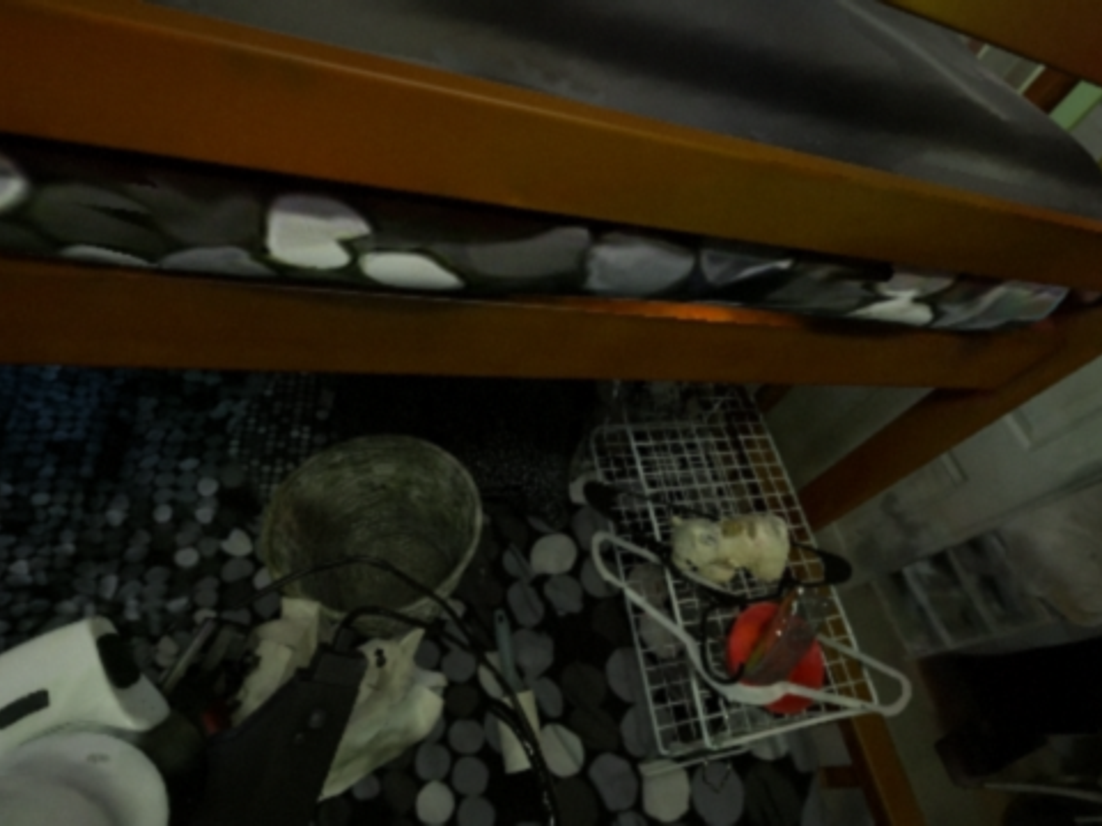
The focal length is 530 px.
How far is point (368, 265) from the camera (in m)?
0.330
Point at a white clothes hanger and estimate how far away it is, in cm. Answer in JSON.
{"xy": [751, 694], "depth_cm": 61.2}
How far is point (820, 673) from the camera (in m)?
0.655
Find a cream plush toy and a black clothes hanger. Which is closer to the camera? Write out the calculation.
Cream plush toy: pixel (717, 544), depth ≈ 66.9 cm
Black clothes hanger: pixel (839, 574), depth ≈ 77.4 cm
Depths: 66.9 < 77.4
Answer: cream plush toy
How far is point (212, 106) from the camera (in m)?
0.246
